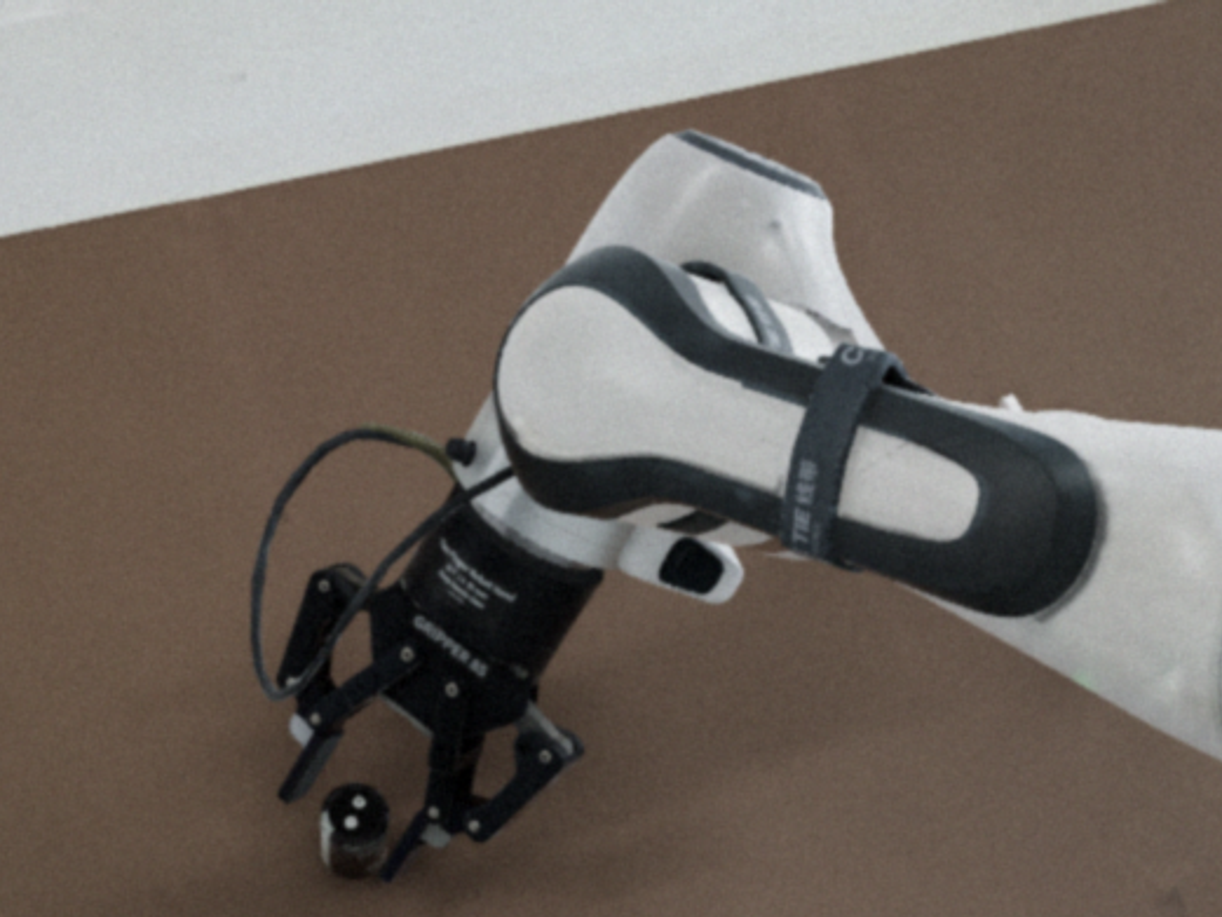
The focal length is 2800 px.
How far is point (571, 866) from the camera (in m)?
1.28
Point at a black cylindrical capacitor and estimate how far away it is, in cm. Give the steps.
Location: (364, 829)
Edge pixels: (321, 831), (389, 831)
Span in pixels = 389 - 321 = 68 px
Actual span ≈ 3.0 cm
Depth = focal length · actual span / span in pixels = 2800 · 3.0 / 68 = 123.5 cm
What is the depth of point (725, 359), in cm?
97.3
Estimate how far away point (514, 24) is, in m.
1.50
